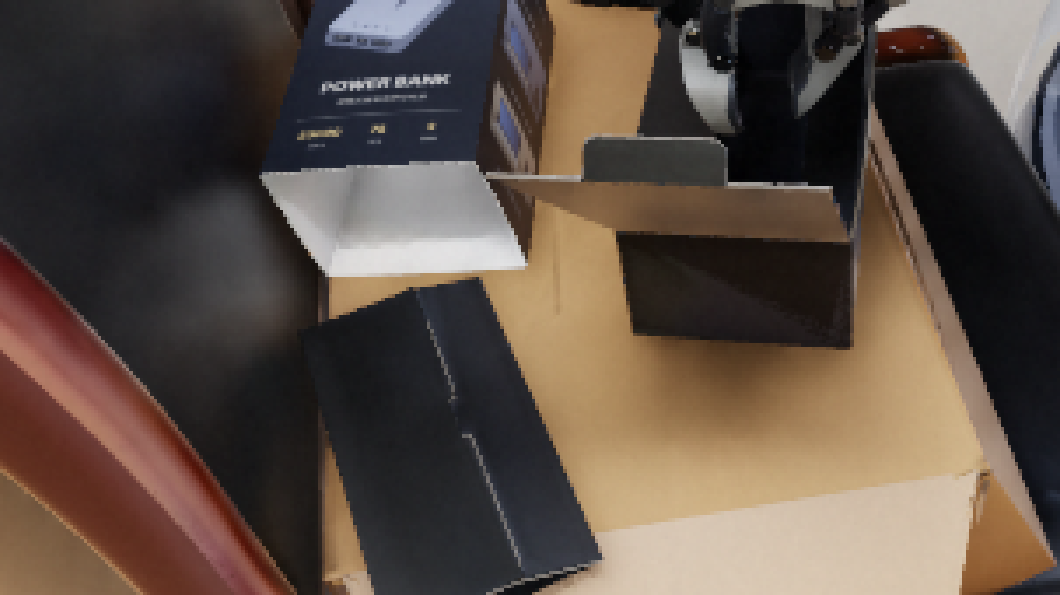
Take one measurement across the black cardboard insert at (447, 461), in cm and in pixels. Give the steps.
Real size ≈ 8.8 cm
Endpoints: (346, 501), (545, 424)
Apparent size = √((545 - 346)² + (501 - 424)²) = 213 px
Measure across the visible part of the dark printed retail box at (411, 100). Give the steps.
Real size ≈ 13.2 cm
Endpoints: (286, 86), (545, 115)
Apparent size = √((545 - 286)² + (115 - 86)²) = 261 px
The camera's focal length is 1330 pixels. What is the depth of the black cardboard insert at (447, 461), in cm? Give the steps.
Distance from the camera = focal length · real size / apparent size = 1330 · 8.8 / 213 = 54.9 cm
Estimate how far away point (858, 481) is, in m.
0.526
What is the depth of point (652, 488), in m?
0.537
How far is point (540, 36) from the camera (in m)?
0.708
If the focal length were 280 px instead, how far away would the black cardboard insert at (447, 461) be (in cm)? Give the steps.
Distance from the camera = focal length · real size / apparent size = 280 · 8.8 / 213 = 11.6 cm
